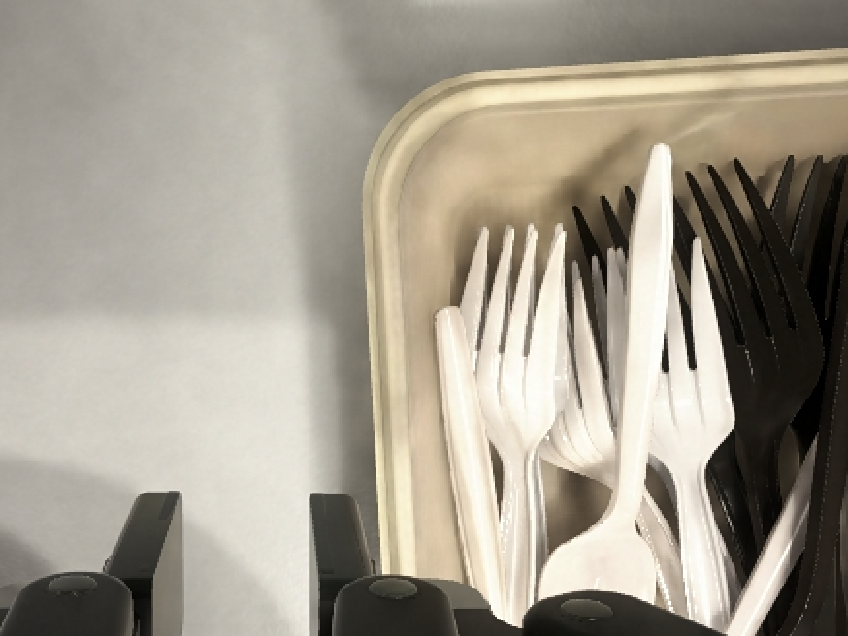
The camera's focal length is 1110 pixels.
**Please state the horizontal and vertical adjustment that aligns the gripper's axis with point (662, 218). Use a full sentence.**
The alignment correction needed for point (662, 218) in the gripper frame is 8.6 cm to the right and 4.7 cm up.

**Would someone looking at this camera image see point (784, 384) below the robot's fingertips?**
No.

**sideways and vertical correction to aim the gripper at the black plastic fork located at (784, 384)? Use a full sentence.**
In its own frame, the gripper should go toward the black plastic fork located at (784, 384) by 11.9 cm to the right and 0.9 cm up.

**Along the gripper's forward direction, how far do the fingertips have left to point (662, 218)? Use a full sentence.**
Along the gripper's pointing direction, point (662, 218) lies ahead of the fingertips by 8.3 cm.

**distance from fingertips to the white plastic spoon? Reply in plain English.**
Straight-line range from the fingertips to the white plastic spoon: 14.2 cm.

